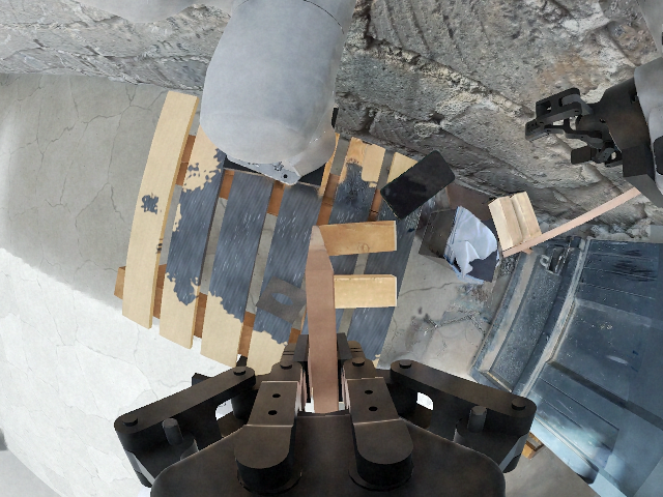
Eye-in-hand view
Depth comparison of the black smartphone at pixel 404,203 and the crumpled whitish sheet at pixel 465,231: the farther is the crumpled whitish sheet.
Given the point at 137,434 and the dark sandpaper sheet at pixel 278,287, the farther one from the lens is the dark sandpaper sheet at pixel 278,287.
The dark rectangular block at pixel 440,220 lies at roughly 36 inches from the camera.
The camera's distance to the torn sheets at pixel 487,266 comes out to 32 inches.
